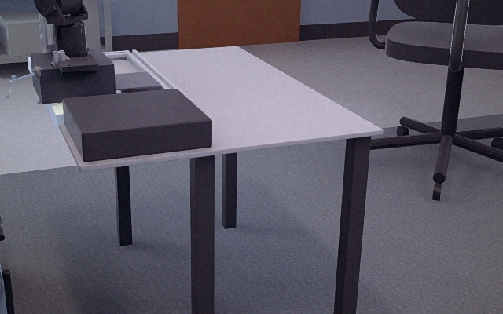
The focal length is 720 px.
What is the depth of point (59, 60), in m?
1.353
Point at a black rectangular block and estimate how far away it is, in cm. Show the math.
Location: (122, 136)
Edges: (67, 130), (211, 118)
Span in the image = √((211 - 67)² + (130 - 118)²) = 144 px
Real span ≈ 24.7 cm
Distance = focal length × real span / span in the image = 720 × 24.7 / 144 = 123.5 cm
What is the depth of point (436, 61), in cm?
226.4
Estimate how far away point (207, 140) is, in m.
1.209
